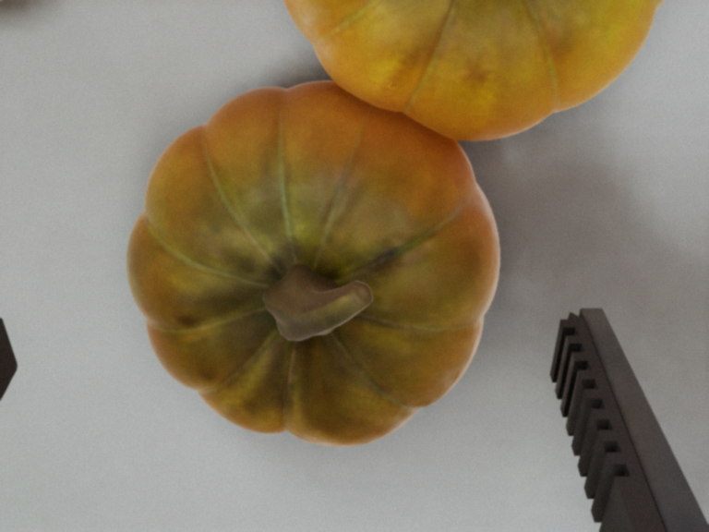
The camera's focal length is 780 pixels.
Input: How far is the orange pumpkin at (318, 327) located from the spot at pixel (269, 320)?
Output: roughly 23 mm
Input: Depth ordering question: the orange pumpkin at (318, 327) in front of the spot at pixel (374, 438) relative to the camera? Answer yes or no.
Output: yes
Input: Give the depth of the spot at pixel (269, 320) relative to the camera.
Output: roughly 158 mm
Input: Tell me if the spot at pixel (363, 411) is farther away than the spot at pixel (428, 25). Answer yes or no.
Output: yes
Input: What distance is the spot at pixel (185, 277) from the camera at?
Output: roughly 152 mm
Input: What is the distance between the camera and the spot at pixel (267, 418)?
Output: roughly 164 mm
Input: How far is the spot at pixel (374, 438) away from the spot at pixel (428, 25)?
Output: roughly 86 mm
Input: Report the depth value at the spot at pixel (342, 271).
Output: roughly 152 mm
